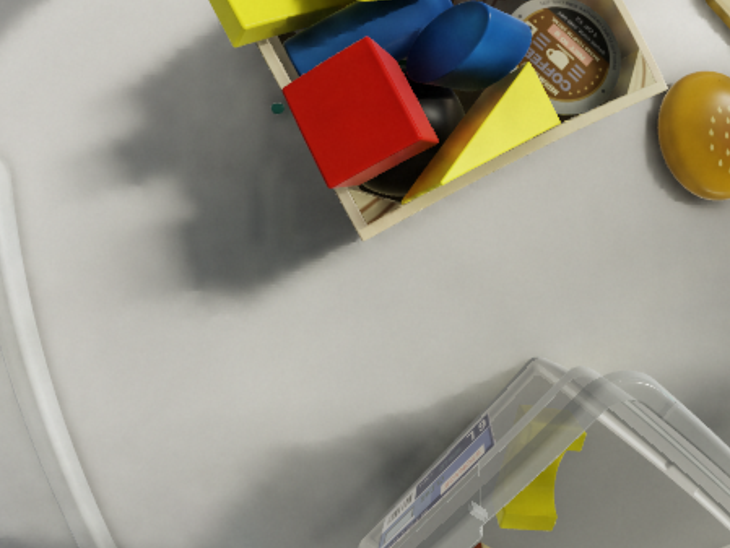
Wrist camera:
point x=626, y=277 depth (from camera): 23.0 centimeters.
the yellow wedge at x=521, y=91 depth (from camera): 15.8 centimeters.
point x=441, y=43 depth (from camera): 15.6 centimeters.
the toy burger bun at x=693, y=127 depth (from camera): 20.0 centimeters.
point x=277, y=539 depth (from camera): 26.9 centimeters.
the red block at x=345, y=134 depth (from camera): 15.1 centimeters.
